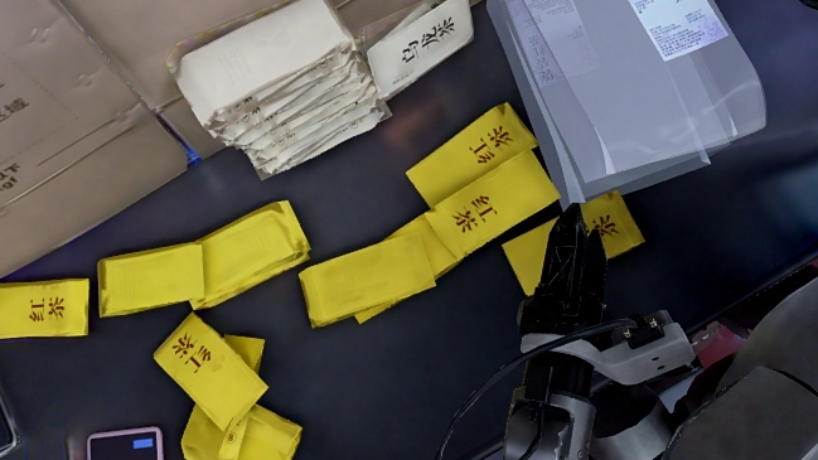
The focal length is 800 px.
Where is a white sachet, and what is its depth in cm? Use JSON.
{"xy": [248, 67], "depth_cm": 64.5}
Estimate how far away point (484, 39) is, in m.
0.84
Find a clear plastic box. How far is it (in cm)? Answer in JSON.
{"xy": [601, 8], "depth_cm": 70.9}
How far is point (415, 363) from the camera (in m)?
0.77
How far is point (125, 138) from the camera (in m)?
0.73
